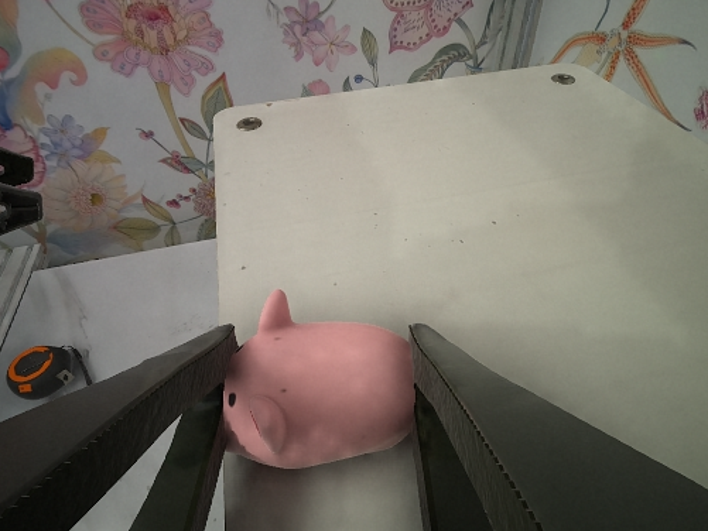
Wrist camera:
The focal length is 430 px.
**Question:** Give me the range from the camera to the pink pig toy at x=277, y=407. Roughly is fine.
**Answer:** 8 cm

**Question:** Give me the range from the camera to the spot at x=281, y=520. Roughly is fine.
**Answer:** 8 cm

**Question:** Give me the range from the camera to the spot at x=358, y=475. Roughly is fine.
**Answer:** 9 cm

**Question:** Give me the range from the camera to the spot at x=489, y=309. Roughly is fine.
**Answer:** 12 cm

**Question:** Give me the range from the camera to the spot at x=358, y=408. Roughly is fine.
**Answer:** 8 cm

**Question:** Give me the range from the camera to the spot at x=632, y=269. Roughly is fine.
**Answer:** 13 cm

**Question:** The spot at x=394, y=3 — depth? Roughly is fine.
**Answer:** 54 cm

